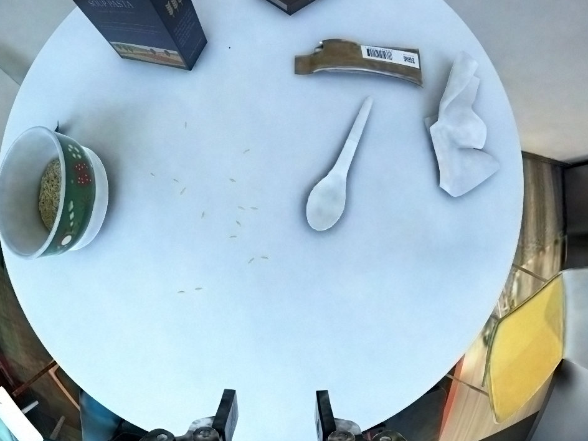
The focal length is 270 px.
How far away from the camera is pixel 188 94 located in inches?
9.84

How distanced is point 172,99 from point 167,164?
0.072 m

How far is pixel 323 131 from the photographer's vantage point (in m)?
0.256

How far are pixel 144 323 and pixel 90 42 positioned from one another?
37.5 cm

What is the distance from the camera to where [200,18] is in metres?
0.251

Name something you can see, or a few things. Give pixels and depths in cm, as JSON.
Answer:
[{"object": "brown wrapped bar", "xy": [408, 63], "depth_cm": 24.3}, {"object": "white crumpled napkin", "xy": [457, 133], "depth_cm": 24.6}, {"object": "white spoon", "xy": [320, 215], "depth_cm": 24.8}]

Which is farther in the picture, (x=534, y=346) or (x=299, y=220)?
(x=534, y=346)

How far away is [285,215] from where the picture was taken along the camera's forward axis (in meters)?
0.253

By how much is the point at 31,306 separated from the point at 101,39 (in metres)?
0.377

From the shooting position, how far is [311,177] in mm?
254

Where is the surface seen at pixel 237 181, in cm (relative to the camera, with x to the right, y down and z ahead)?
(-5.3, -3.7, 25.1)

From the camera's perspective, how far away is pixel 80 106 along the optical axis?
24.3 centimetres

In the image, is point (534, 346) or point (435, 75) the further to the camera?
point (534, 346)

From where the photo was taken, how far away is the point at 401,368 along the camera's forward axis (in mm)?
257

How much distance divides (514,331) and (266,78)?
874 mm

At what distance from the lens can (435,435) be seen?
16.87 inches

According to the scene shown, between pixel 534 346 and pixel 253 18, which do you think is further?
pixel 534 346

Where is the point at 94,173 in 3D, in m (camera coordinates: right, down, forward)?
(-0.185, -0.044, 0.205)
